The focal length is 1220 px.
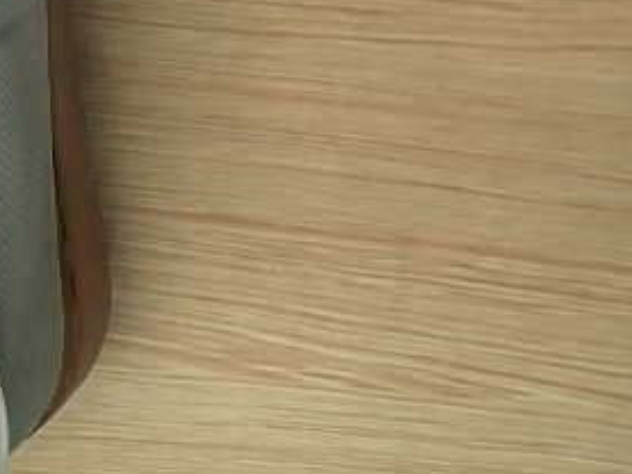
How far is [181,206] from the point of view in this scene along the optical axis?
0.272 m

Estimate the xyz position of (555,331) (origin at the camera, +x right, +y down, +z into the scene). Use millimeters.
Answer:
(54, 21, 271)

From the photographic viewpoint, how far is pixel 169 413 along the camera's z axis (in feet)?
0.937

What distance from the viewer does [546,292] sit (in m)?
0.269

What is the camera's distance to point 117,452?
28.9cm

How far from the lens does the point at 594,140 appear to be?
10.17 inches

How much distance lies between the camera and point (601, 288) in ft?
0.876

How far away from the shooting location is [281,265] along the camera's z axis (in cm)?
27.3

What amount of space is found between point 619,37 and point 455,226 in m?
0.054

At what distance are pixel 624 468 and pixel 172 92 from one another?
0.133 metres

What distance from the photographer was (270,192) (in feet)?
0.881

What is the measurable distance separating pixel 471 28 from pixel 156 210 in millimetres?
80

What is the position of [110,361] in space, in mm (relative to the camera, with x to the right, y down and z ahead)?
(-47, 28, 283)

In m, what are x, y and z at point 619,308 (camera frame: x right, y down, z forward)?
(0.067, 0.016, 0.268)

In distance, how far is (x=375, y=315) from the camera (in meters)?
0.274
